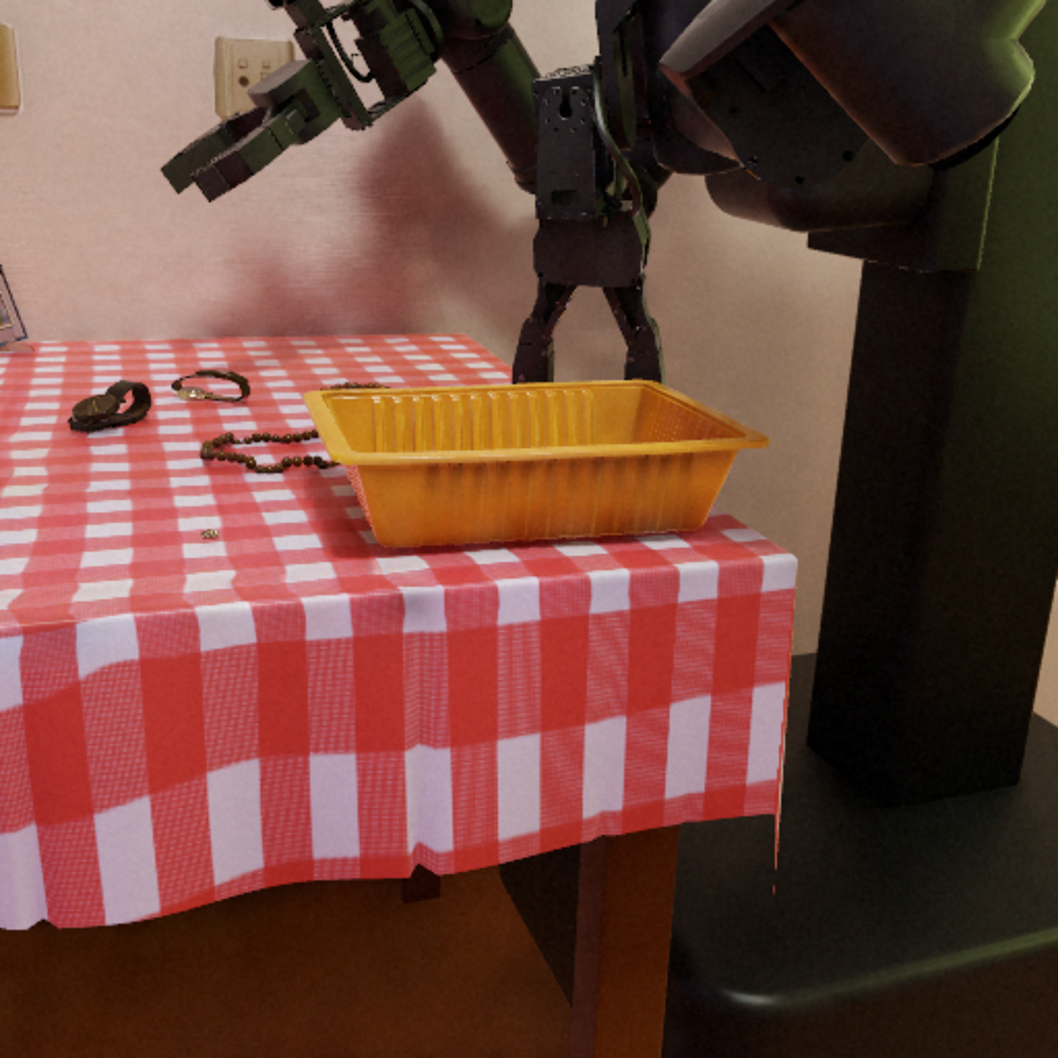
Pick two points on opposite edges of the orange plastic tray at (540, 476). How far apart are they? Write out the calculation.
Real span ≈ 22.8 cm
Opposite edges: (345, 469), (735, 456)
Span in the image = √((735 − 345)² + (469 − 456)²) = 390 px
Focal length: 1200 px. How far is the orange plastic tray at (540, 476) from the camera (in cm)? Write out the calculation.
Distance from the camera = focal length × real span / span in the image = 1200 × 22.8 / 390 = 70.2 cm
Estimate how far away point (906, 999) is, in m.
0.984
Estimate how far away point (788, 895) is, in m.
1.070
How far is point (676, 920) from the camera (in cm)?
103.3
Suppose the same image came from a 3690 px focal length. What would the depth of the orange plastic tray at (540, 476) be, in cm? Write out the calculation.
Distance from the camera = focal length × real span / span in the image = 3690 × 22.8 / 390 = 215.7 cm
